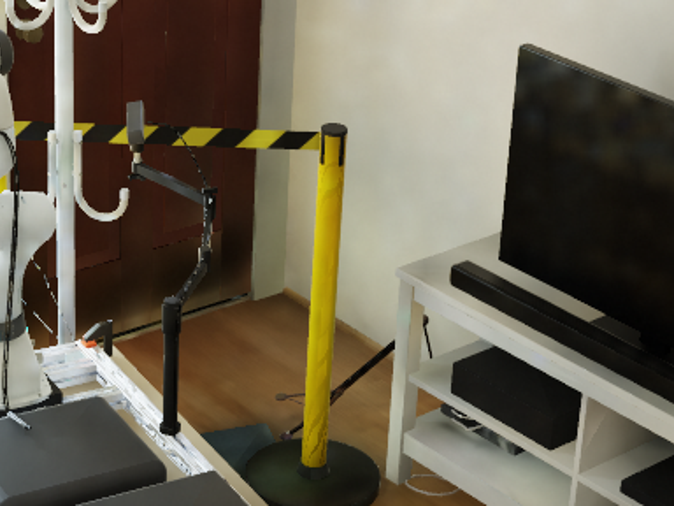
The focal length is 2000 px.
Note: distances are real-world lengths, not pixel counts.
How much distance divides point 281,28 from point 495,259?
1.140m

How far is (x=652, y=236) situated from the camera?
454.6 centimetres

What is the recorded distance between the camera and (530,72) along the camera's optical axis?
4708 mm

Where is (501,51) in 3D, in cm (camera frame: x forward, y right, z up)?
(519.7, 42.7, 52.3)

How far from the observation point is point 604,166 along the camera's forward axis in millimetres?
4603

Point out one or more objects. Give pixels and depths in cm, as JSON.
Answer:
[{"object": "white coat rack", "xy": [58, 160], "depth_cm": 442.5}]

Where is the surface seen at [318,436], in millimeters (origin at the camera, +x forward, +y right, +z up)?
(5145, -47, -473)

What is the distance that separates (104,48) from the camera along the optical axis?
5459mm

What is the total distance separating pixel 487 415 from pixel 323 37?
4.512 ft

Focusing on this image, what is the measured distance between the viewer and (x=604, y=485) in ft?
15.383

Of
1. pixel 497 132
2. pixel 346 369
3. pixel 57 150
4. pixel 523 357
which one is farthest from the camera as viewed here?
pixel 346 369

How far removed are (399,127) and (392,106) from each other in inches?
2.46

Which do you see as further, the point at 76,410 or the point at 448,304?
the point at 448,304

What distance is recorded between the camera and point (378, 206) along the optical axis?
576.5 cm

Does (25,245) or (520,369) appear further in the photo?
(520,369)

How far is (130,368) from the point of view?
420.4 centimetres

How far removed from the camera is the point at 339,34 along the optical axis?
571.3 centimetres

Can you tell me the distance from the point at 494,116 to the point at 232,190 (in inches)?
39.60
